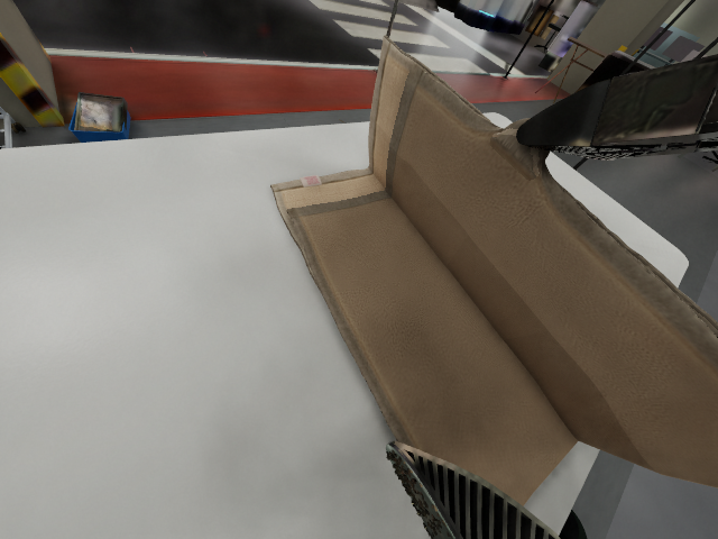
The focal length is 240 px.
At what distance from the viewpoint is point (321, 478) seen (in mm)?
185

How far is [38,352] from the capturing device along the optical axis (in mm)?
183

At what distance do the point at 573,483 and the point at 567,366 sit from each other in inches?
5.07

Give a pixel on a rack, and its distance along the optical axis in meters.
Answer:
(7, 143), 1.073 meters

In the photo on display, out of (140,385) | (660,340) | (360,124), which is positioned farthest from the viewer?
(360,124)

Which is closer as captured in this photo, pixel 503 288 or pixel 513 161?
pixel 513 161

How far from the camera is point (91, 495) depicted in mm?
153

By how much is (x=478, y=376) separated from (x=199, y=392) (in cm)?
26.1

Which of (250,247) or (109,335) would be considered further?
(250,247)

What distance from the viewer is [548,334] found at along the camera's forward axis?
0.664ft

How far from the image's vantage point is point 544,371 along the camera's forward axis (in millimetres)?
234

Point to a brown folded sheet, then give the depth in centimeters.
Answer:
(447, 310), 28.3 centimeters

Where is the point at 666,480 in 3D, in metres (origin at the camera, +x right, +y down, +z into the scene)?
(1.359, 0.928, 1.059)

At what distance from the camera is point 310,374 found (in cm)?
22.2

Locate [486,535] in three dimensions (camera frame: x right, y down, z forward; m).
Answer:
(0.036, 0.076, 0.068)

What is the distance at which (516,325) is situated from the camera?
237 mm

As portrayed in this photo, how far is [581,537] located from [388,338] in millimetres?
870

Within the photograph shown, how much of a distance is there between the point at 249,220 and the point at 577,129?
0.300 m

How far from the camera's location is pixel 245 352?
218 mm
